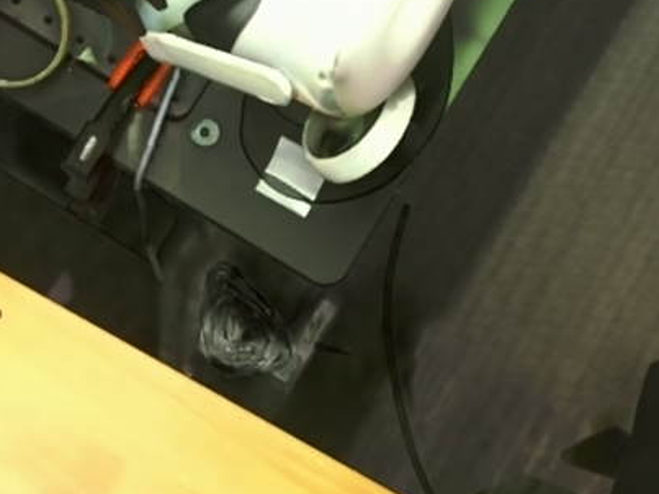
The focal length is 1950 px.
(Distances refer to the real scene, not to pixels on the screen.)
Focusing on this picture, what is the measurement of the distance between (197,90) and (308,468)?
0.899ft

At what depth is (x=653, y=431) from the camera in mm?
2112

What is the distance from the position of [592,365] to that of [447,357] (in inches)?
6.71

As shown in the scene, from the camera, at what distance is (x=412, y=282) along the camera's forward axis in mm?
2235

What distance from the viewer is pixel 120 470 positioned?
132.1 centimetres

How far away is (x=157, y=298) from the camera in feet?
7.246

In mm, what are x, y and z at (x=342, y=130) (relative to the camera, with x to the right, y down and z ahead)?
(9, -78, 1313)

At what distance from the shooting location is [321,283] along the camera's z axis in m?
1.369

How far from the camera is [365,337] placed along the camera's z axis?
2.220 metres

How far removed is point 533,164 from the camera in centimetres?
227.0

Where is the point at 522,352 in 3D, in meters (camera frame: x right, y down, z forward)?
(0.222, 0.121, 2.231)

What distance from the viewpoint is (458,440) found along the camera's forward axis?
220.8 cm

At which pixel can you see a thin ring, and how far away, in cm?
[59, 58], 134.8 cm
